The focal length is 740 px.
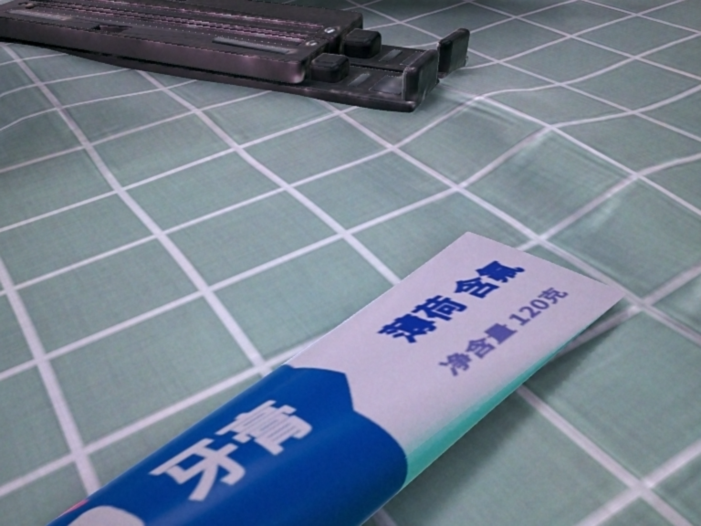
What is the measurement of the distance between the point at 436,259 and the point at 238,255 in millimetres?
63

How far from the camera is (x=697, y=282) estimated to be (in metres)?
0.195

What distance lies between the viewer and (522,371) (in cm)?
16.5

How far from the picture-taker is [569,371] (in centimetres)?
17.8

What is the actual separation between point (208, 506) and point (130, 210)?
6.08 inches

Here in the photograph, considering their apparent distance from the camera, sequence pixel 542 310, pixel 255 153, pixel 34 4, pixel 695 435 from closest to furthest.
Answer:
pixel 695 435 → pixel 542 310 → pixel 255 153 → pixel 34 4

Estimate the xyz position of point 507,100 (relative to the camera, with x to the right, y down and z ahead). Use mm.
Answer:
(60, -62, 284)

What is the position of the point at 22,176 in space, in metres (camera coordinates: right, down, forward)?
(-0.123, -0.032, 0.276)

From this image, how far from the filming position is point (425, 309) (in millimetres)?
179

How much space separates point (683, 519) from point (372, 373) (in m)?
0.067

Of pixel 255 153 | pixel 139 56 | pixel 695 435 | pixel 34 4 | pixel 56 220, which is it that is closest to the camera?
pixel 695 435

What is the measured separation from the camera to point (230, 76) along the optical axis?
335 mm

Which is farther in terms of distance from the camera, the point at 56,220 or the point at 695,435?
the point at 56,220

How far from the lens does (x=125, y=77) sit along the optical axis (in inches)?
13.92

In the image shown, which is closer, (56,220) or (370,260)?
(370,260)

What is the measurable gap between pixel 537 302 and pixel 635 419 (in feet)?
0.120

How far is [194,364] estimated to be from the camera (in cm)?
18.9

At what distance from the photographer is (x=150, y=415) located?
17.6 centimetres

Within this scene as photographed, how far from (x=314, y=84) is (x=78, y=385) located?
0.585ft

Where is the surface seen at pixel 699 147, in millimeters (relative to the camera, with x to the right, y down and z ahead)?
(124, -41, 261)

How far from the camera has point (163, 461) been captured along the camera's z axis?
131mm

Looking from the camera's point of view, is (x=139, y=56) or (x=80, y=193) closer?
(x=80, y=193)

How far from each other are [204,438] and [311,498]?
2.3cm
